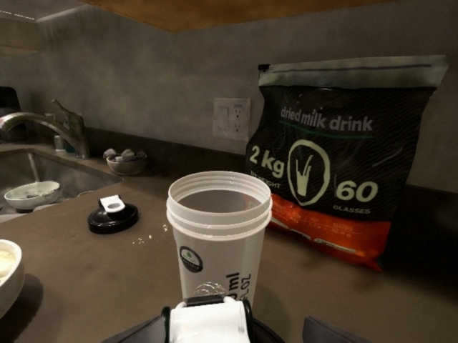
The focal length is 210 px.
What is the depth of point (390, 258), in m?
0.380
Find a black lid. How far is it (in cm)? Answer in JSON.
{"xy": [114, 211], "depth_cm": 41.2}
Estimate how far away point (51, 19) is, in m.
0.914
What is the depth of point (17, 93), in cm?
129.3
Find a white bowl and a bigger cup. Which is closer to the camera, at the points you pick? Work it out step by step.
White bowl: pixel (10, 284), depth ≈ 23.4 cm
Bigger cup: pixel (220, 261), depth ≈ 16.3 cm
Comparison: 16.3 < 23.4
Closer: bigger cup
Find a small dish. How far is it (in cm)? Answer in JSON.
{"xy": [138, 164], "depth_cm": 70.9}
